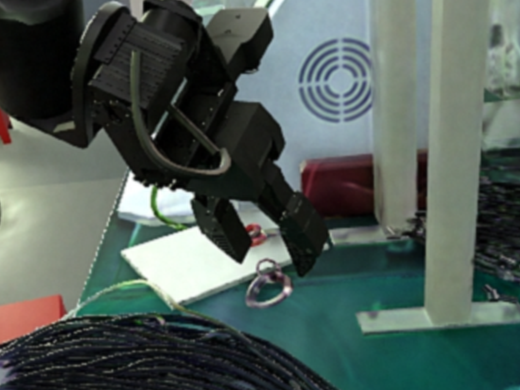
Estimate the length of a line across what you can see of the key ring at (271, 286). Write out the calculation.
Real size ≈ 3.6 cm
Endpoints: (254, 281), (290, 293)
Apparent size = sqrt((290 - 254)^2 + (293 - 281)^2) = 38 px
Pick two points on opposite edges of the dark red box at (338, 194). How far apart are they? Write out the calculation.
Real size ≈ 7.0 cm
Endpoints: (335, 157), (340, 218)
Apparent size = sqrt((340 - 335)^2 + (218 - 157)^2) = 61 px
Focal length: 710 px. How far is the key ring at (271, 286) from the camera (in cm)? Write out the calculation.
Depth = focal length * real size / apparent size = 710 * 3.6 / 38 = 67.3 cm
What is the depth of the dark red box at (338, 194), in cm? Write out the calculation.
Depth = focal length * real size / apparent size = 710 * 7.0 / 61 = 81.5 cm
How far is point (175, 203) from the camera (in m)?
0.89
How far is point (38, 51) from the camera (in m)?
0.46
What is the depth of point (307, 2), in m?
0.75
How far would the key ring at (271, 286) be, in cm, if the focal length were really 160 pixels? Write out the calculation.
Depth = focal length * real size / apparent size = 160 * 3.6 / 38 = 15.2 cm
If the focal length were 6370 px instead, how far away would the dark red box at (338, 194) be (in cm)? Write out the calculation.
Depth = focal length * real size / apparent size = 6370 * 7.0 / 61 = 731.0 cm
